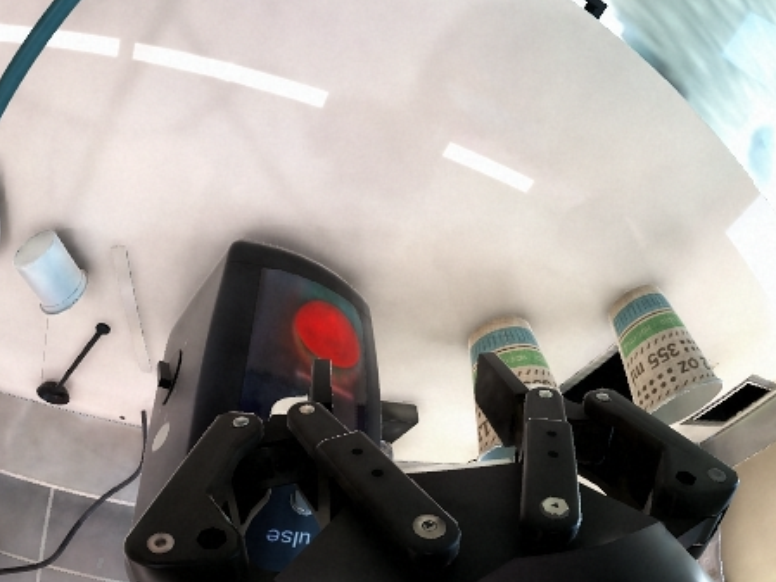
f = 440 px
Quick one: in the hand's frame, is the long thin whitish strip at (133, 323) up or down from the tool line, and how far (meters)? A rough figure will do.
0.04 meters down
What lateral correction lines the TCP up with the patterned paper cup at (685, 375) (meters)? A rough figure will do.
0.25 meters to the right
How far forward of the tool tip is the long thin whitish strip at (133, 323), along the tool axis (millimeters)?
~175 millimeters
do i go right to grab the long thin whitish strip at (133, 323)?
No
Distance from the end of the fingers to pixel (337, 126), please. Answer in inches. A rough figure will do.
~5 inches
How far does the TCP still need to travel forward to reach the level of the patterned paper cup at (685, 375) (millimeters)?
~73 millimeters
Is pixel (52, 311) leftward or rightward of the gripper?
Left
